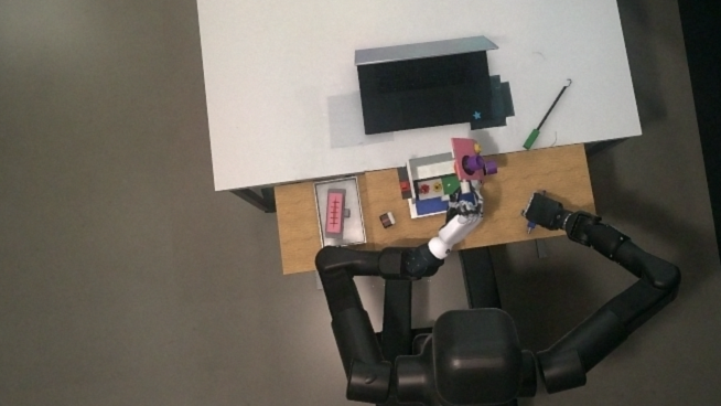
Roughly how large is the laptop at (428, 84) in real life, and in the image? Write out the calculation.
Physical size ≈ 37.1 cm
Endpoints: (360, 92), (489, 77)
Apparent size = √((489 − 360)² + (92 − 77)²) = 130 px
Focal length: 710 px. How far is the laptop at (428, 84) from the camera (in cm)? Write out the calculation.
Depth = focal length × physical size / apparent size = 710 × 37.1 / 130 = 202.6 cm
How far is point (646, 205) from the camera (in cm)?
276.2
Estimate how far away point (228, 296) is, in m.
2.66
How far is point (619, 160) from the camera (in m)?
2.79
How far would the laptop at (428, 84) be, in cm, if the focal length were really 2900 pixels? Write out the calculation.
Depth = focal length × physical size / apparent size = 2900 × 37.1 / 130 = 827.6 cm
